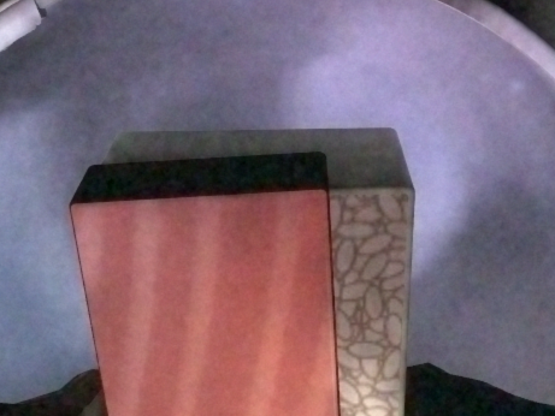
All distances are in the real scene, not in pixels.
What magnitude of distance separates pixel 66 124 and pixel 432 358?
82 mm

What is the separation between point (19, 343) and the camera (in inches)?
7.17

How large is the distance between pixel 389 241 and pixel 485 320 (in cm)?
8.2

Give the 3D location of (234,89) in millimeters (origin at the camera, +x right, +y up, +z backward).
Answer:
(-7, 21, -173)

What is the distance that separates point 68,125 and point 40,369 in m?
0.046

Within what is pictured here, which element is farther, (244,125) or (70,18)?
(244,125)

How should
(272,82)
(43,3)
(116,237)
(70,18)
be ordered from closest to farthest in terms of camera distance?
1. (116,237)
2. (43,3)
3. (70,18)
4. (272,82)

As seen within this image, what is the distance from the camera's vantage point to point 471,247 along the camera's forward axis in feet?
0.600

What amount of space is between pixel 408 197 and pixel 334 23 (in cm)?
6.6

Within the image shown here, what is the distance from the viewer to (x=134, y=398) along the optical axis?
4.08 inches

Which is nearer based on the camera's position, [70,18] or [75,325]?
[70,18]

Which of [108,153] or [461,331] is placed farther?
[461,331]

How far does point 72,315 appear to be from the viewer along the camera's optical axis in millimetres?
190

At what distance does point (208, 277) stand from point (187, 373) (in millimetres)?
11

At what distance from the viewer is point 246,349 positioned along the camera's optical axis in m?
0.101

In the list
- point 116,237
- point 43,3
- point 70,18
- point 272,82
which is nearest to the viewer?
point 116,237

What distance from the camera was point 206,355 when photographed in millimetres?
101

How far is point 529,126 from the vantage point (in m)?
0.159

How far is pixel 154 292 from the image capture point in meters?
0.099

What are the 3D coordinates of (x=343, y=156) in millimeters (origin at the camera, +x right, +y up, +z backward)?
(8, 6, -116)

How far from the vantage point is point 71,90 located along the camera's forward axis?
16.9cm

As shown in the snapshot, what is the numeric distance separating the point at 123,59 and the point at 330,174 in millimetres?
70

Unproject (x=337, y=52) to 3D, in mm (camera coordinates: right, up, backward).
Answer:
(10, 27, -170)
